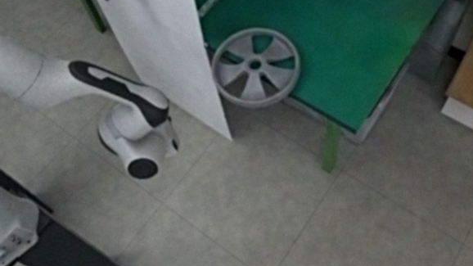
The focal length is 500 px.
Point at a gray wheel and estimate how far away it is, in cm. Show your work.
Pixel: (231, 44)
Edges: (211, 67), (300, 67)
Size in pixels = 300 - 211 = 89 px
Actual size ≈ 29.4 cm
Depth = focal length * actual size / size in pixels = 500 * 29.4 / 89 = 165.2 cm
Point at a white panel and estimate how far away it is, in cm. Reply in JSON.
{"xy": [194, 90], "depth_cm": 219.8}
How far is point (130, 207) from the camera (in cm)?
230.4
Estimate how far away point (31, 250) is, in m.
1.425
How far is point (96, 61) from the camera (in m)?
2.765
